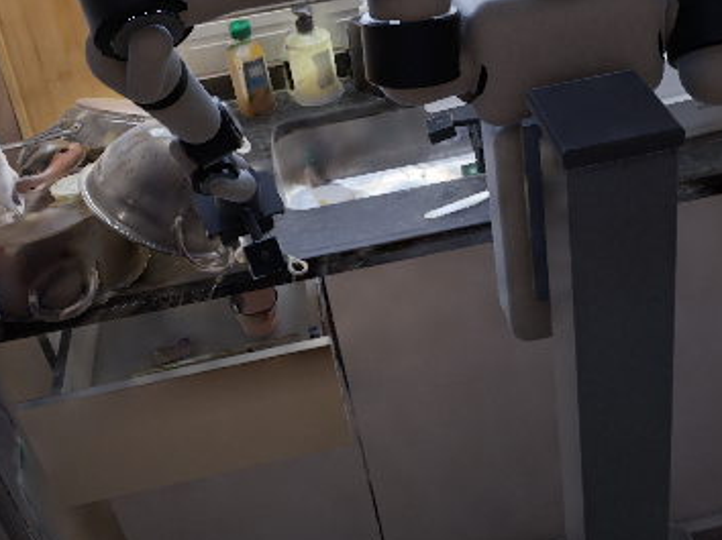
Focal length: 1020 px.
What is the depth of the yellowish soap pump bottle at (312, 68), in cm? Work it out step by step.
Real size ≈ 12.5 cm
Edges: (306, 32), (320, 105)
Size in the image = √((320 − 306)² + (105 − 32)²) = 74 px
Depth = focal length × real size / size in the image = 1020 × 12.5 / 74 = 172.3 cm
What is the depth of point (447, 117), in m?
1.565
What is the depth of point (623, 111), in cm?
90.7
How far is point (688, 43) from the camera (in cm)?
97.3
